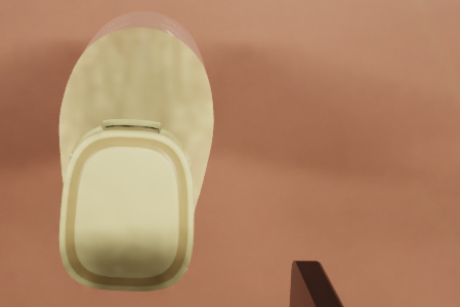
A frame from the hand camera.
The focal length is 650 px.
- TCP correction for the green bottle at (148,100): Right: 0.01 meters, up: 0.03 meters.
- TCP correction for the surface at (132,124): Right: 0.00 meters, up: 0.03 meters.
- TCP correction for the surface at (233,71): Right: 0.06 meters, up: 0.01 meters.
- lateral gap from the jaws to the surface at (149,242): Right: 0.01 meters.
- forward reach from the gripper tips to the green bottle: 0.06 meters.
